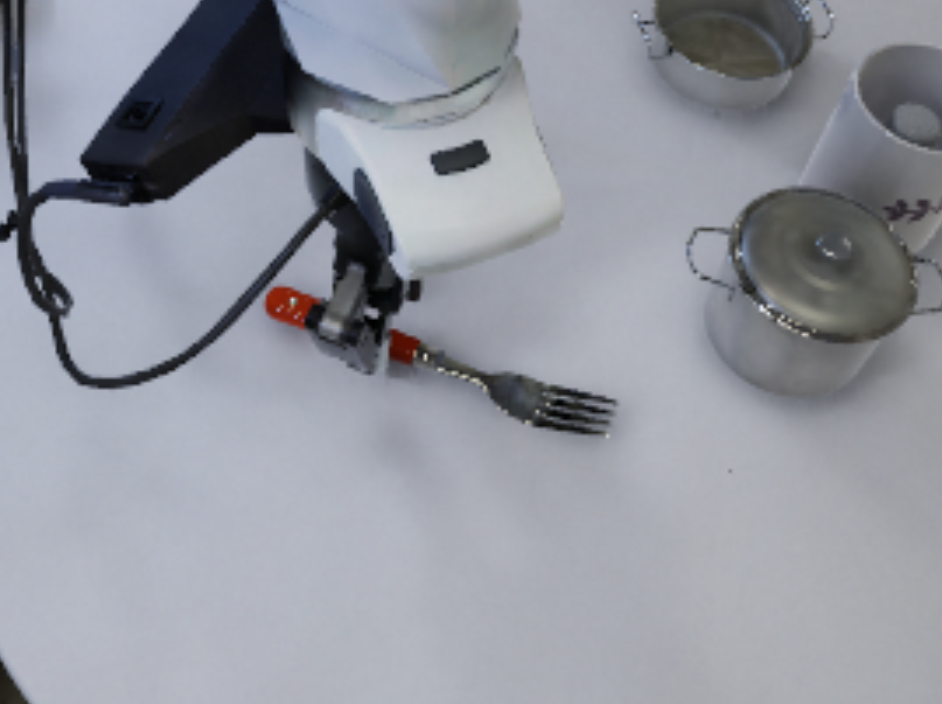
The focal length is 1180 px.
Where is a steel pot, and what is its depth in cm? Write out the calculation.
Location: (733, 323)
Edge pixels: (686, 260), (840, 384)
Span in the image = √((840 − 686)² + (384 − 260)²) = 198 px
Physical span ≈ 10.5 cm
Distance from the camera = focal length × physical span / span in the image = 1180 × 10.5 / 198 = 62.6 cm
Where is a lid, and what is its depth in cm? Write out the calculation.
Location: (803, 278)
Edge pixels: (735, 266), (916, 266)
Span in the image = 916 − 735 = 181 px
Physical span ≈ 9.3 cm
Distance from the camera = focal length × physical span / span in the image = 1180 × 9.3 / 181 = 60.6 cm
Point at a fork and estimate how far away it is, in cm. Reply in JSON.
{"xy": [513, 401], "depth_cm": 61.2}
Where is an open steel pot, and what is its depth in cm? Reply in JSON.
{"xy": [761, 26], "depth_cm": 77.9}
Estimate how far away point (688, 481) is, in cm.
59.5
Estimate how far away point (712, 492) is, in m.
0.59
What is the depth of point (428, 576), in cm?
56.0
